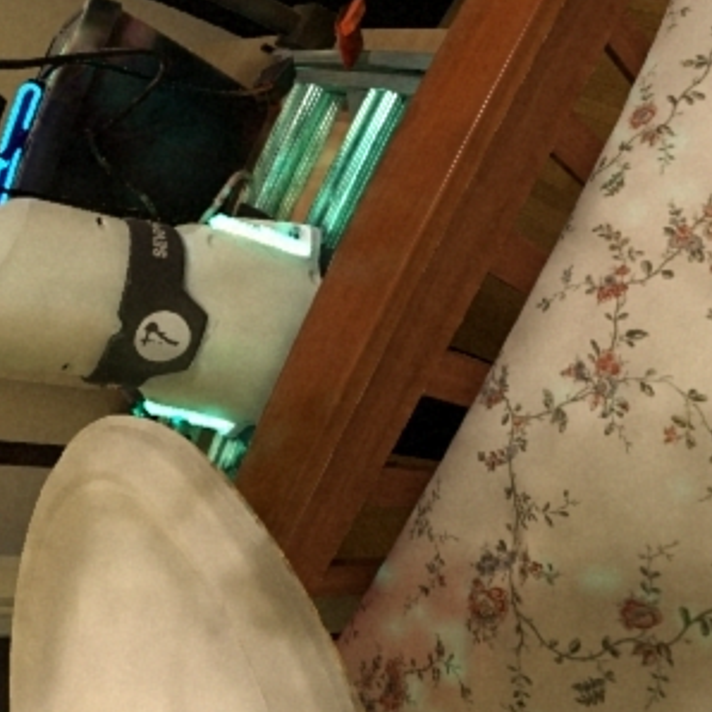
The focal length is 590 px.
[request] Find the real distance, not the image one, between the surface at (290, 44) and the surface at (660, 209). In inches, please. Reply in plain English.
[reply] Looks like 16.2 in.
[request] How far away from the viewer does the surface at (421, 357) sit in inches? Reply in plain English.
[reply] 15.9 in or so.
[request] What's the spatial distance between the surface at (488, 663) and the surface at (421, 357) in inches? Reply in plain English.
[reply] Around 8.3 in.
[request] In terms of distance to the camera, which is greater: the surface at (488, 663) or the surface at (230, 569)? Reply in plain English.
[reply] It's the surface at (488, 663).
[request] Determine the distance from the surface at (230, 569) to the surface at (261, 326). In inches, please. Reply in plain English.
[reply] About 11.5 in, straight-line.
